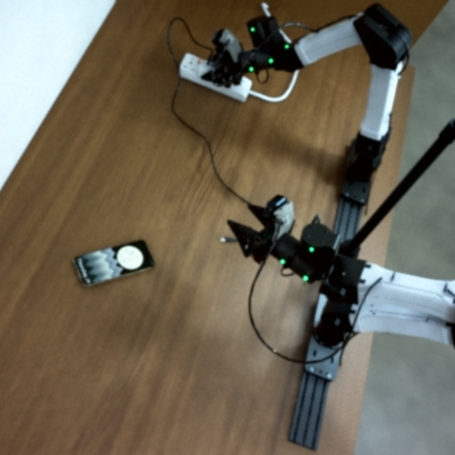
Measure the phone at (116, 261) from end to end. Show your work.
True size ≈ 16.6 cm
Endpoints: (77, 272), (150, 252)
Size in pixels = sqrt((150 - 77)^2 + (272 - 252)^2) = 76 px
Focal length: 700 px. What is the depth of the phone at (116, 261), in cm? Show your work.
Depth = focal length * true size / size in pixels = 700 * 16.6 / 76 = 152.9 cm
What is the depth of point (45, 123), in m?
1.643
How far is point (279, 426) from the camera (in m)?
1.401
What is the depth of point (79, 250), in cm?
148.9
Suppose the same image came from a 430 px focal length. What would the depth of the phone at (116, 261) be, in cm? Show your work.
Depth = focal length * true size / size in pixels = 430 * 16.6 / 76 = 93.9 cm
